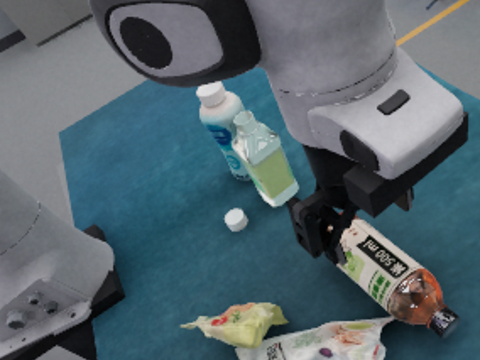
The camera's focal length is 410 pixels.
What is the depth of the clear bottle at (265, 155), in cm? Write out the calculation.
True size ≈ 6.5 cm
Edge pixels: (245, 168), (282, 146)
Apparent size = √((282 - 245)² + (168 - 146)²) = 43 px
Depth = focal length · true size / apparent size = 410 · 6.5 / 43 = 62.0 cm
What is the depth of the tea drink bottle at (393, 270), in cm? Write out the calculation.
True size ≈ 6.4 cm
Edge pixels: (372, 297), (407, 253)
Apparent size = √((407 - 372)² + (297 - 253)²) = 56 px
Depth = focal length · true size / apparent size = 410 · 6.4 / 56 = 46.9 cm
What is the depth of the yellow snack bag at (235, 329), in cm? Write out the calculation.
True size ≈ 4.8 cm
Edge pixels: (231, 306), (238, 346)
Apparent size = √((238 - 231)² + (346 - 306)²) = 41 px
Depth = focal length · true size / apparent size = 410 · 4.8 / 41 = 48.0 cm
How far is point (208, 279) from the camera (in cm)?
60.7
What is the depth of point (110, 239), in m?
0.722
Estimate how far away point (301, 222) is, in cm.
34.3
